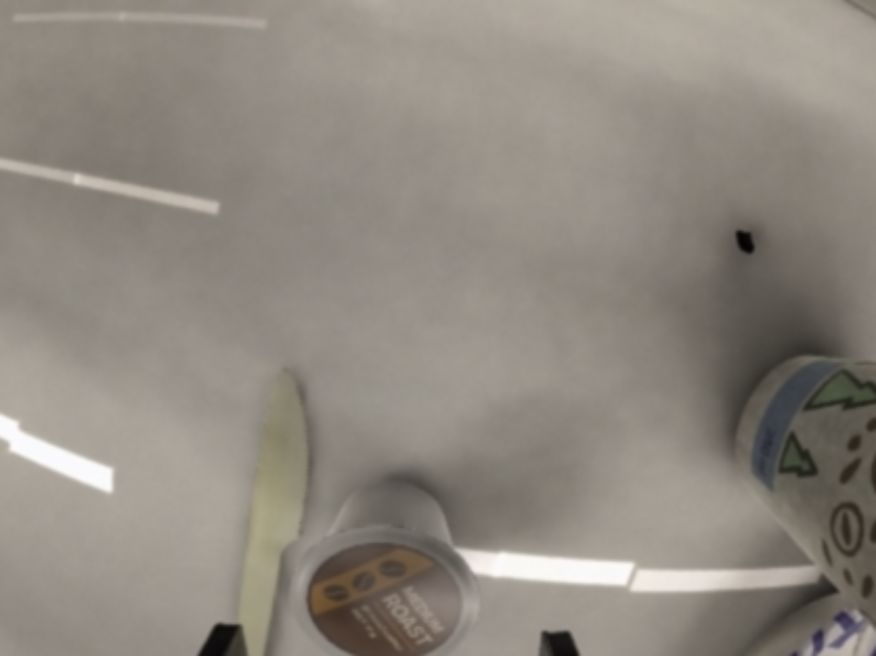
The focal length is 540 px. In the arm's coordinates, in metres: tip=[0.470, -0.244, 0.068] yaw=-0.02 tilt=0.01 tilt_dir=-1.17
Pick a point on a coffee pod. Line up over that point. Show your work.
Coffee pod: at (380, 558)
Where the gripper would land: (394, 622)
Offset right in the picture ≈ -0.002 m
Offset up in the picture ≈ 0.020 m
Picture right, in the arm's axes = (cos(yaw), sin(yaw)) = (cos(-0.02), sin(-0.02)) = (1.000, -0.020)
Picture up, in the arm's axes = (-sin(yaw), cos(yaw)) = (0.020, 1.000)
Move = offset right * picture right + offset up * picture up = -0.002 * (1.000, -0.020) + 0.020 * (0.020, 1.000) = (-0.002, 0.020) m
Goal = tip + move = (0.470, -0.244) + (-0.002, 0.020) = (0.468, -0.224) m
Distance to move = sqrt((-0.002)^2 + 0.020^2) = 0.02010 m
Lined up to begin with (within 0.02 m)? 0.02010 >= 0.02, so no
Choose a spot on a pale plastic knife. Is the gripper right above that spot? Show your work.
Pale plastic knife: at (267, 527)
Where the gripper would land: (394, 622)
Offset right in the picture ≈ -0.045 m
Offset up in the picture ≈ 0.003 m
Picture right, in the arm's axes = (cos(yaw), sin(yaw)) = (cos(-0.02), sin(-0.02)) = (1.000, -0.020)
Picture up, in the arm's axes = (-sin(yaw), cos(yaw)) = (0.020, 1.000)
Move = offset right * picture right + offset up * picture up = -0.045 * (1.000, -0.020) + 0.003 * (0.020, 1.000) = (-0.045, 0.004) m
Goal = tip + move = (0.470, -0.244) + (-0.045, 0.004) = (0.425, -0.240) m
Distance to move = sqrt((-0.045)^2 + 0.004^2) = 0.045 m
Lined up (within 0.02 m)? 0.045 >= 0.02, so no
